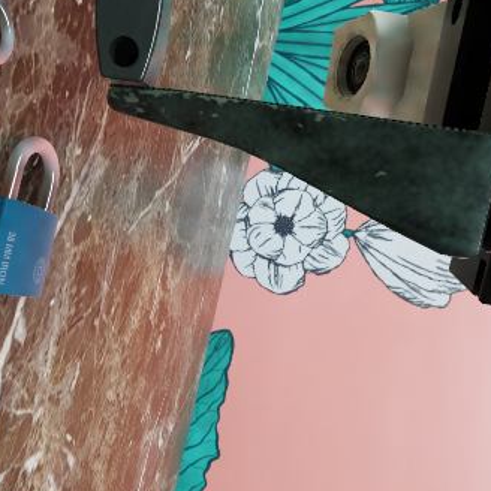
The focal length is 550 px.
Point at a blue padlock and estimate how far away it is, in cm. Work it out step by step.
Position in the image: (15, 258)
Endpoints: (2, 294), (40, 137)
Size in the image = √((40 − 2)² + (294 − 137)²) = 162 px
Real size ≈ 5.9 cm
Distance = focal length × real size / size in the image = 550 × 5.9 / 162 = 20.0 cm
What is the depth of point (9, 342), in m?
0.226
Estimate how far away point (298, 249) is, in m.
0.614
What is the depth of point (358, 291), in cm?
59.0
